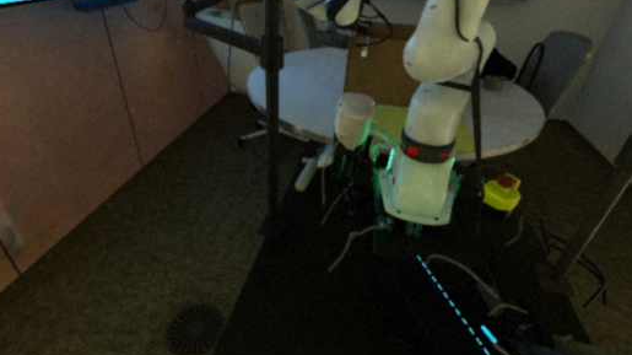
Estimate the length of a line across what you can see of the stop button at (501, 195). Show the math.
Real size ≈ 10.8 cm
Opposite edges: (498, 218), (505, 174)
Size in pixels = √((505 - 498)² + (218 - 174)²) = 45 px
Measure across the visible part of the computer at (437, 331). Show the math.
Real size ≈ 8.6 cm
Opposite edges: (415, 345), (462, 318)
Size in pixels = √((462 - 415)² + (345 - 318)²) = 54 px
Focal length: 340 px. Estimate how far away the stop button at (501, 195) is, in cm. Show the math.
Depth = focal length × real size / size in pixels = 340 × 10.8 / 45 = 81.6 cm
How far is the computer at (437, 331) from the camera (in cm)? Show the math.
Depth = focal length × real size / size in pixels = 340 × 8.6 / 54 = 54.1 cm
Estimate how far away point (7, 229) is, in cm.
141.7
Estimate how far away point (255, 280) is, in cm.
64.9
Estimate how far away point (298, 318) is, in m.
0.586
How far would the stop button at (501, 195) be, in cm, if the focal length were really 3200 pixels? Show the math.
Depth = focal length × real size / size in pixels = 3200 × 10.8 / 45 = 768.0 cm
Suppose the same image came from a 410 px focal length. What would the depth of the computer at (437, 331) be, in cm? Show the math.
Depth = focal length × real size / size in pixels = 410 × 8.6 / 54 = 65.3 cm
